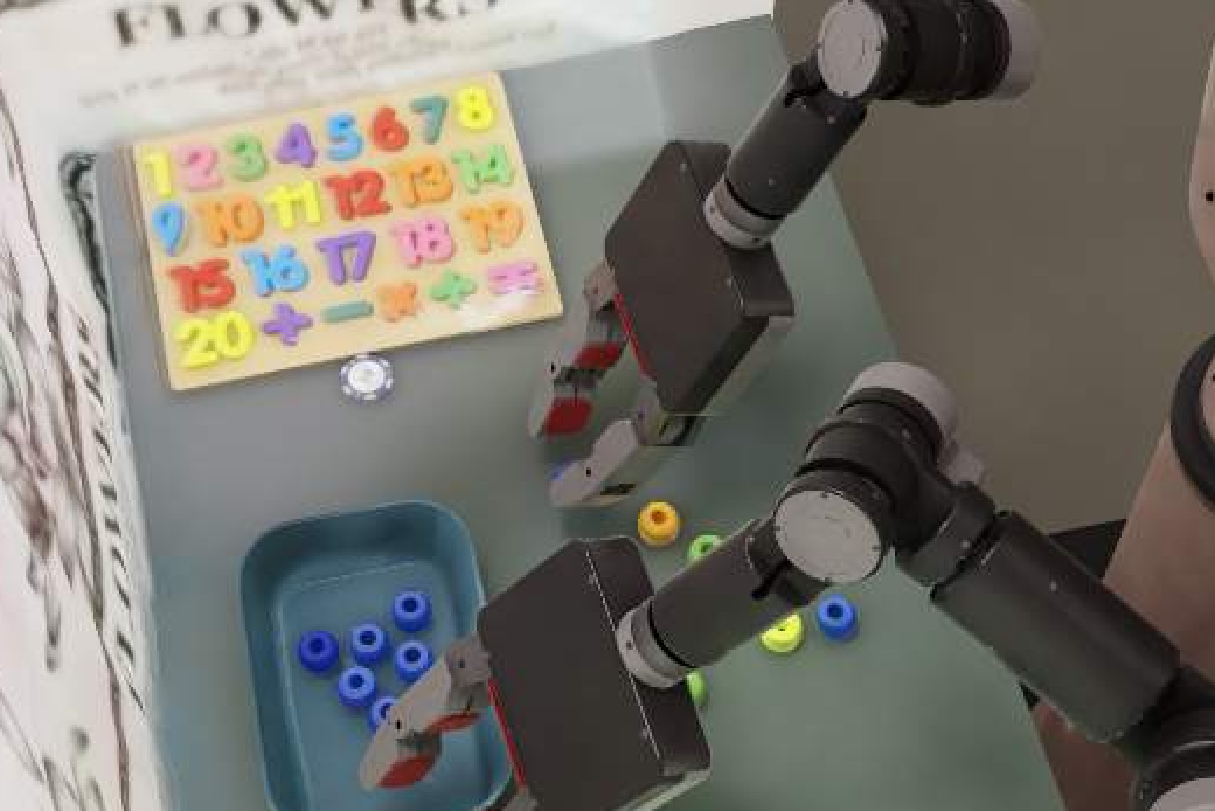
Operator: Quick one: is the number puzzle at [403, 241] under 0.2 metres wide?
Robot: No
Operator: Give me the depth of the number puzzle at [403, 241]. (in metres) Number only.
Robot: 1.7
